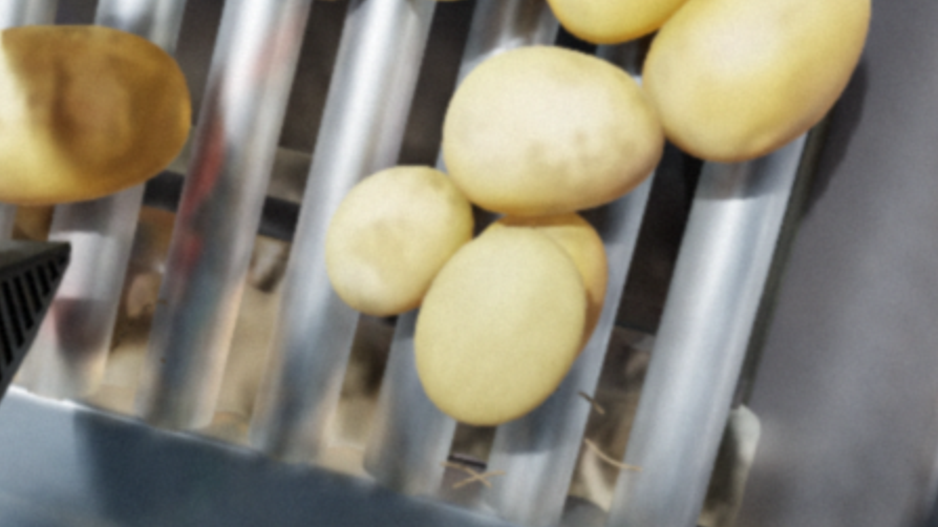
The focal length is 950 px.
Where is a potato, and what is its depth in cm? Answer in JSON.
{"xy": [525, 137], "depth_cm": 18.9}
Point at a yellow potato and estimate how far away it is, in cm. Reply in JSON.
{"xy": [108, 101], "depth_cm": 20.3}
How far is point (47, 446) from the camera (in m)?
0.241
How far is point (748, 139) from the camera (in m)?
0.196
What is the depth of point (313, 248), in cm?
23.2
